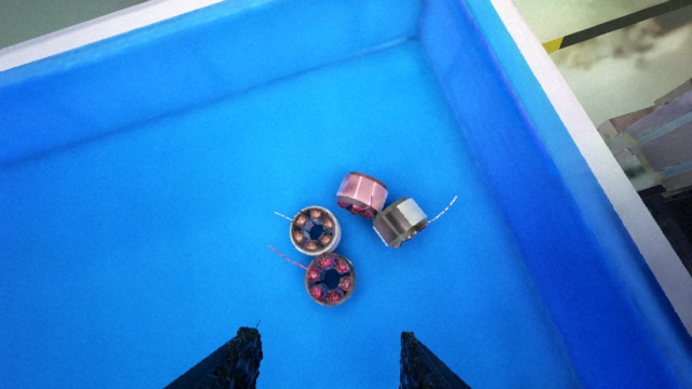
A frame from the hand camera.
Tell me if the copper wound stator at <322, 218> is beyond 0.1m from the camera. (yes/no)
yes
Does the red wound stator at <358, 201> lie beyond 0.1m of the camera? (yes/no)
yes
The spot at <105, 362> is how far from the camera, in m?
0.215
Quick one: depth of the spot at <283, 150>, in m?
0.250
quick q: the spot at <480, 128> under 0.4m from the cam? (yes/no)
yes
